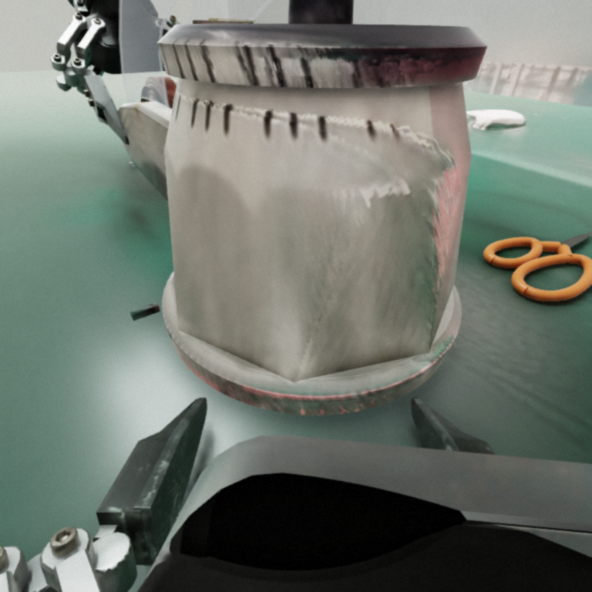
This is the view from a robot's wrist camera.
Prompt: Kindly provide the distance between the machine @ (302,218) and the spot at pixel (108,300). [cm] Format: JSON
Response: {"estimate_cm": 16.9}

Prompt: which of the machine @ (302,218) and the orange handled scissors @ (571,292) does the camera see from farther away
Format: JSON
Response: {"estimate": "orange handled scissors"}

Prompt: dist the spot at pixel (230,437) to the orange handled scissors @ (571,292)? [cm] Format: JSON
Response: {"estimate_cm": 22.6}

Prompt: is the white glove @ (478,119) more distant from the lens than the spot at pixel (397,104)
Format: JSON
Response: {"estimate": true}

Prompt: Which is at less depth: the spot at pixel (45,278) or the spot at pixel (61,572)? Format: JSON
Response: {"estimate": "spot at pixel (61,572)"}

